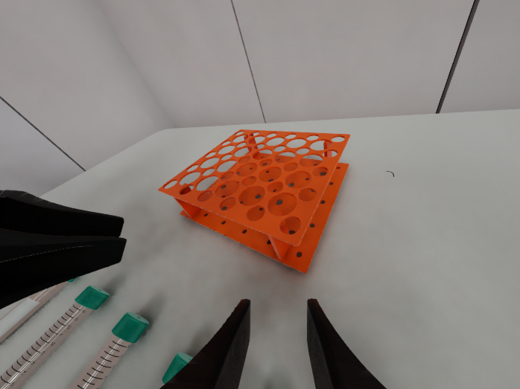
Estimate the sideways and vertical offset of the test tube near (117,347) from the gripper's line of sight.
Left: 0.128 m, down: 0.054 m.
Sideways and up-down adjustment to point the claw at the orange test tube rack near (272,216)?
Left: 0.007 m, up: 0.045 m.
Fingertips to point (367,152), what's the distance?
0.267 m.
Operator question: how far should I jog the arm left/right and up/down to center on point (417,112)?
Right: 0.289 m, up: 0.208 m.
Which side would I find point (502,276) on relative to my fingers, left or right?
Right.
How far into the scene is the test tube near (117,347), counting from the camera?
0.136 m.
